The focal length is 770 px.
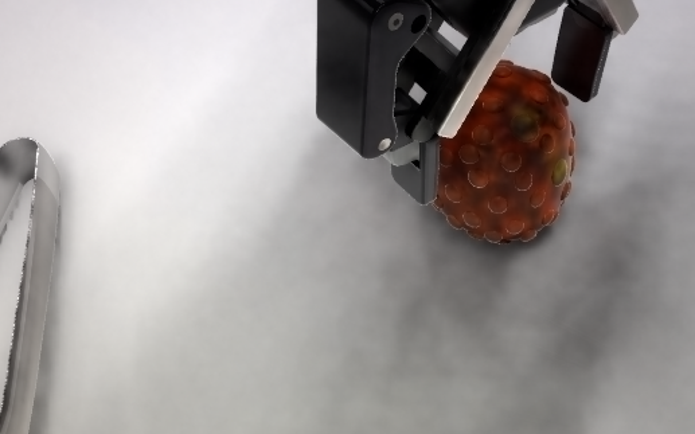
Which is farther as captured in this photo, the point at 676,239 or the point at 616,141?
the point at 616,141

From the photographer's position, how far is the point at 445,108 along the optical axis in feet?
0.817

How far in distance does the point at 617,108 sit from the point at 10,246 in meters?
0.283

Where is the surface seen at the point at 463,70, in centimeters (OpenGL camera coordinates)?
(3.7, 4.7, -24.4)

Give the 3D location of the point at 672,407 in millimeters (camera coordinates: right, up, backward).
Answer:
(116, -68, -267)

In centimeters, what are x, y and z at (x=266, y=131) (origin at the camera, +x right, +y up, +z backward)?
(-3.8, 4.1, -37.1)

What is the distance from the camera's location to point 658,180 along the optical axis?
1.093ft

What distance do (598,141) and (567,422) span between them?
5.57 inches

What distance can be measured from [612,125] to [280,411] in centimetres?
20.3

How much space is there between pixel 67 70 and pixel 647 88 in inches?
11.66

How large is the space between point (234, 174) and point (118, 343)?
94 mm

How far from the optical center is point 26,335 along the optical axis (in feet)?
0.928

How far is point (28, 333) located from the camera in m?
0.285

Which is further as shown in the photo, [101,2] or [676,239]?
[101,2]

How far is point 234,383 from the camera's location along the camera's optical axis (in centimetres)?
28.8

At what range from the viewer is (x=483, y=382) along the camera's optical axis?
27.9 centimetres

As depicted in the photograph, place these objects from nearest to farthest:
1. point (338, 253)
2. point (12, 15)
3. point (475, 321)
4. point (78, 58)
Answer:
point (475, 321) → point (338, 253) → point (78, 58) → point (12, 15)

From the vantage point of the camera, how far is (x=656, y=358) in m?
0.280

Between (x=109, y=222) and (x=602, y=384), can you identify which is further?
(x=109, y=222)

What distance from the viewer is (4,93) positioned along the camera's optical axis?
40.2cm

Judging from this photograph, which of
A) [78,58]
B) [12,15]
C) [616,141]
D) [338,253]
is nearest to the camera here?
[338,253]

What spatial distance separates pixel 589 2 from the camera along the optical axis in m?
0.280

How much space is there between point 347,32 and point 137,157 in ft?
0.577
